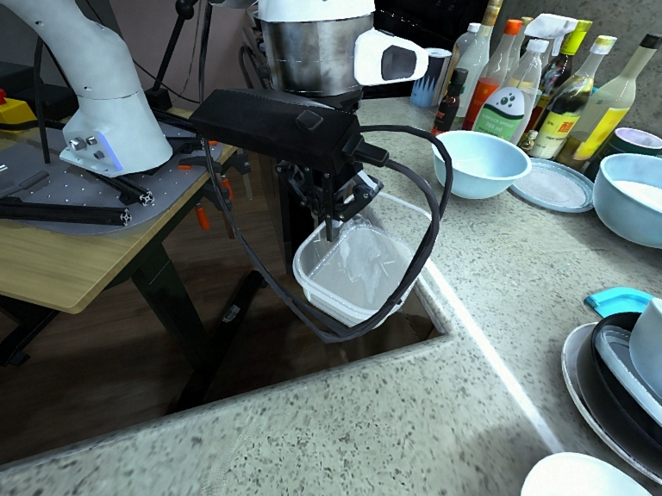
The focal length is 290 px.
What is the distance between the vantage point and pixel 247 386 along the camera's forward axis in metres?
1.140

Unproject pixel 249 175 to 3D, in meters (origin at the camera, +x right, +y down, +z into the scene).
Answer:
(-0.589, -0.526, 2.125)

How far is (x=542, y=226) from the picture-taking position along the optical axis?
21.81 inches

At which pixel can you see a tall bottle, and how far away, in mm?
[594,121], 609 mm

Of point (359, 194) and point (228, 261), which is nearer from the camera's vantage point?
point (359, 194)

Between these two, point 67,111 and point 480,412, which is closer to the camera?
point 480,412

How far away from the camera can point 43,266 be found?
0.479 metres

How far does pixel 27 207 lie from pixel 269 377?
3.016 ft

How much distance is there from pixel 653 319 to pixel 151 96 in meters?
1.114

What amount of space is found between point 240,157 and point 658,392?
88.3 centimetres

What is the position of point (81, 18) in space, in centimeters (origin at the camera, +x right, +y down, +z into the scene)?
(-38.2, -35.2, 45.1)

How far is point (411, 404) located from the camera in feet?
1.075

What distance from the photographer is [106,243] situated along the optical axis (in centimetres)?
52.3

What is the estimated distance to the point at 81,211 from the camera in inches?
20.73

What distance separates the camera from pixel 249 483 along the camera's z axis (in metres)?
0.273

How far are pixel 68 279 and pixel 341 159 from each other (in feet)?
1.694

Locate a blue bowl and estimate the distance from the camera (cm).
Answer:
[620, 214], 49.3 cm

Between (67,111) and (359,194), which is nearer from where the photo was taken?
(359,194)

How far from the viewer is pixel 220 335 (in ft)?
3.916
